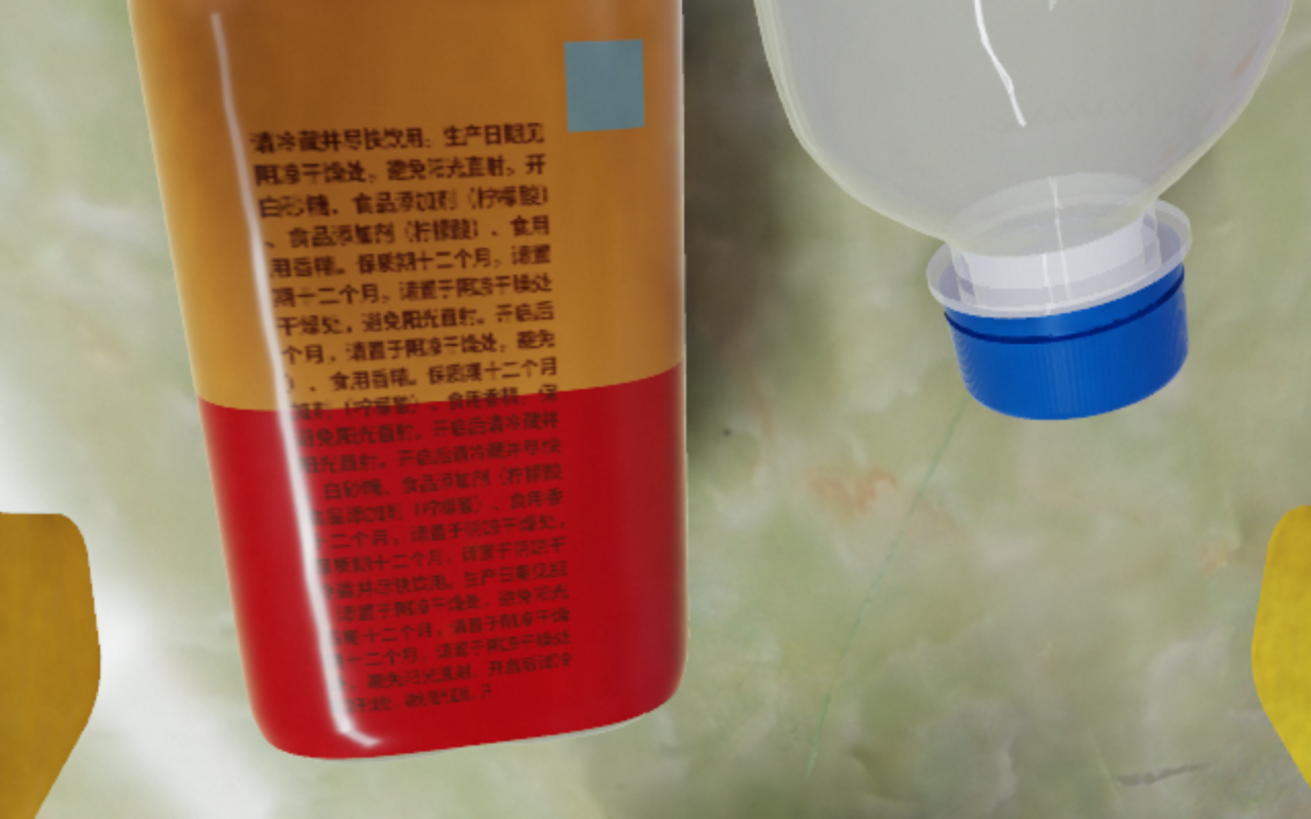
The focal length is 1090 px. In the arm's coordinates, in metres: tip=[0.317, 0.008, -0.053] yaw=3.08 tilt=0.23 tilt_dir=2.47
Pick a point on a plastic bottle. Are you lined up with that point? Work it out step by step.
Plastic bottle: at (453, 357)
Going straight down, the gripper lands at: (600, 390)
Offset right in the image ≈ -0.015 m
Offset up in the image ≈ 0.005 m
Image right, in the arm's axes = (cos(yaw), sin(yaw)) = (cos(3.08), sin(3.08)) = (-0.998, 0.062)
Image up, in the arm's axes = (-sin(yaw), cos(yaw)) = (-0.062, -0.998)
Move = offset right * image right + offset up * image up = -0.015 * (-0.998, 0.062) + 0.005 * (-0.062, -0.998) = (0.015, -0.006) m
Target = tip + move = (0.317, 0.008) + (0.015, -0.006) = (0.332, 0.002) m
Distance to move = sqrt(0.015^2 + (-0.006)^2) = 0.016 m
Lined up (within 0.02 m)? 0.016 < 0.02, so yes
